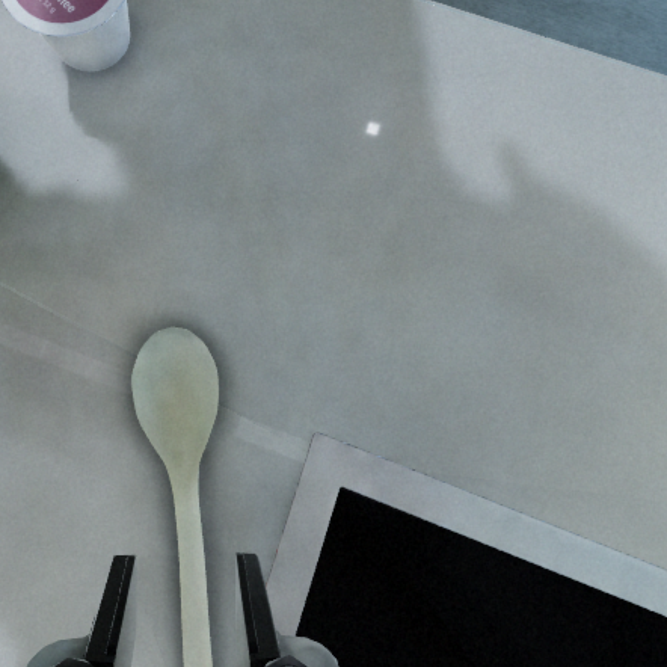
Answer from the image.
Which is nearer in depth, pixel (x=162, y=14) or pixel (x=471, y=79)?
Answer: Pretty sure it's pixel (x=162, y=14).
Depth check: which is nearer the camera, pixel (x=49, y=498) or pixel (x=288, y=627)?
Answer: Pixel (x=49, y=498) is nearer the lens.
Length of the straight line joining pixel (x=471, y=79) and the pale spoon seen at (x=174, y=420), in centimetres?
Answer: My estimate is 20.1 centimetres.
Figure out whether pixel (x=346, y=655) or pixel (x=193, y=547) is nearer the camera.
Answer: Going with pixel (x=193, y=547).
depth from camera for the pale spoon seen at (x=174, y=420)
I need it in centimetres.
Answer: It's 18.9 centimetres away.
Check whether the distance from the camera to pixel (x=257, y=406) is below 12 centimetres. (yes/no)
Answer: no
Please determine how far apart pixel (x=193, y=547) and pixel (x=288, y=627) are. I need it in centimetres.
Answer: Close to 5.0 centimetres.
